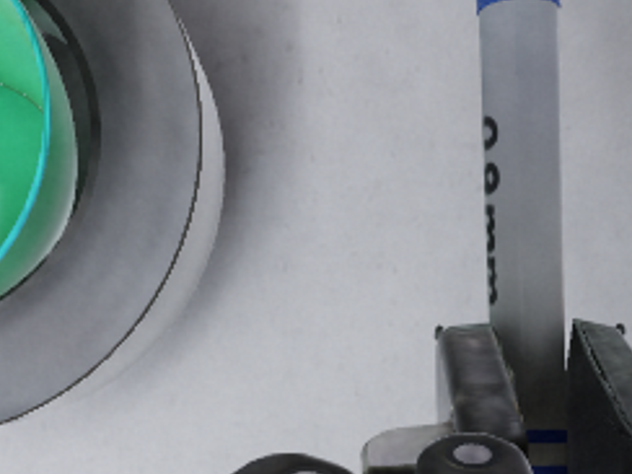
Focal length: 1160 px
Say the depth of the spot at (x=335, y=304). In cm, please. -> 27.1 centimetres
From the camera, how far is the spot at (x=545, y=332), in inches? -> 6.5 inches
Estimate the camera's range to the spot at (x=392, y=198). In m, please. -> 0.273 metres
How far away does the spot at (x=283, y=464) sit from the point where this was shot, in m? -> 0.123 metres
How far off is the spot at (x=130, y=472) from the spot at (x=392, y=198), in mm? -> 89 millimetres
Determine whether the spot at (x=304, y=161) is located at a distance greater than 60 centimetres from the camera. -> no
